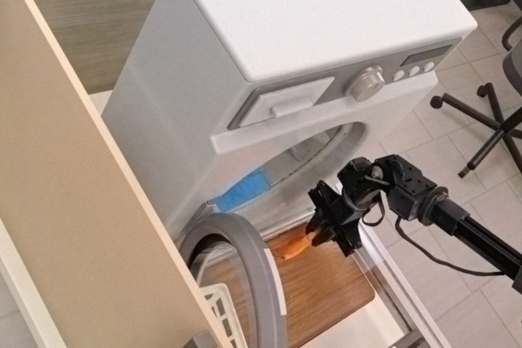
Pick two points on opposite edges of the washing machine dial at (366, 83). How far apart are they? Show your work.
Actual span ≈ 4.6 cm
Opposite edges: (347, 96), (382, 73)
Span in the image = √((382 - 347)² + (96 - 73)²) = 42 px
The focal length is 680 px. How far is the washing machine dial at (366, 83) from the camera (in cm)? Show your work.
Depth = focal length · actual span / span in the image = 680 · 4.6 / 42 = 74.5 cm
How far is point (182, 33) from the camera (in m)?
0.635
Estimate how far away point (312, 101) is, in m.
0.708
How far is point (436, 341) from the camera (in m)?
1.127
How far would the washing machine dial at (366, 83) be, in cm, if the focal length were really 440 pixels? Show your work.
Depth = focal length · actual span / span in the image = 440 · 4.6 / 42 = 48.2 cm
